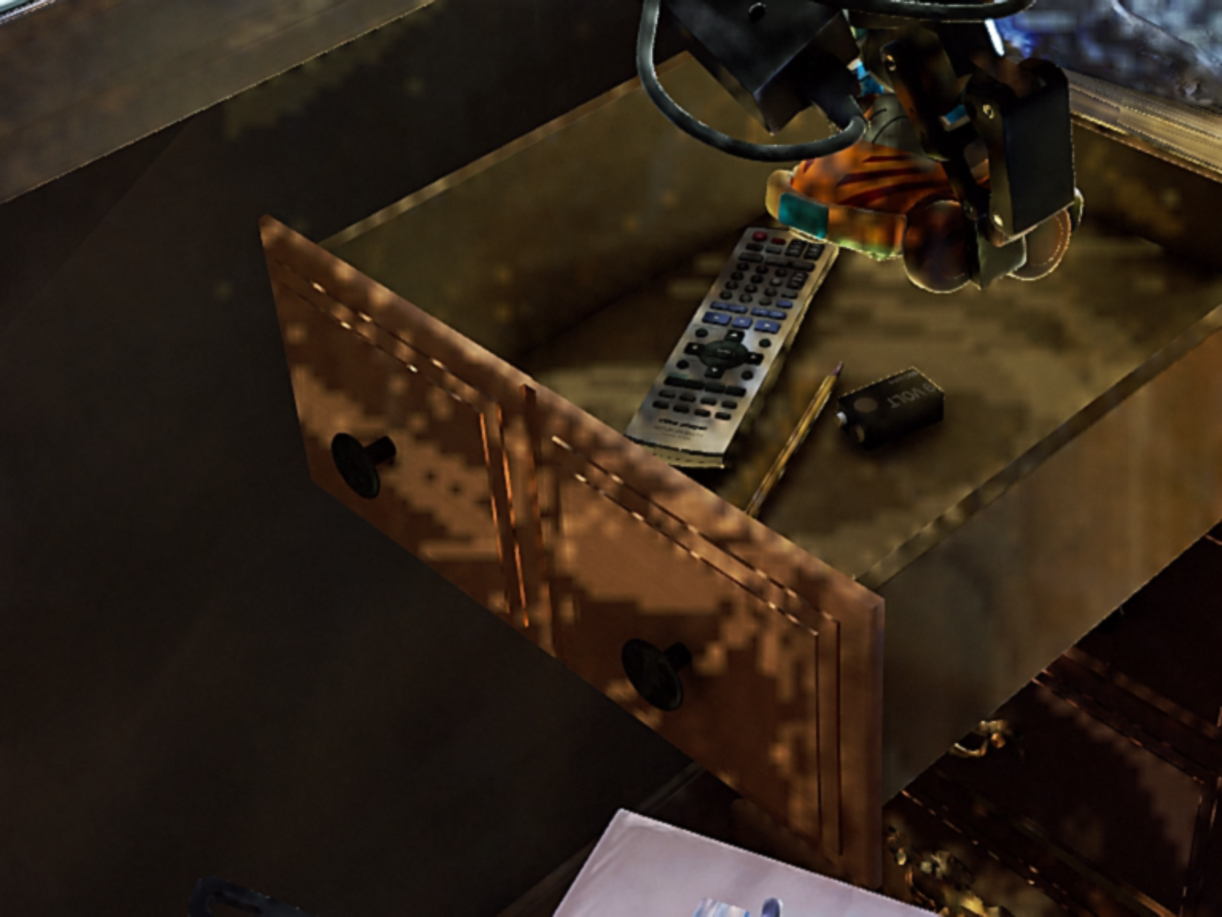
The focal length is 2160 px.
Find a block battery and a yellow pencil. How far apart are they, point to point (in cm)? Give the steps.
Block battery: at (898, 409), depth ≈ 99.7 cm
Yellow pencil: at (790, 454), depth ≈ 99.3 cm
Offset across the image ≈ 5.4 cm
Depth offset = 99.7 − 99.3 = 0.4 cm
Total distance = √(offset across the image² + depth offset²) = √(5.4² + 0.4²) = 5.4 cm
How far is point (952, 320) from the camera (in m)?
1.080
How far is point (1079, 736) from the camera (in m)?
1.162
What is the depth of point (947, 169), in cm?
75.0
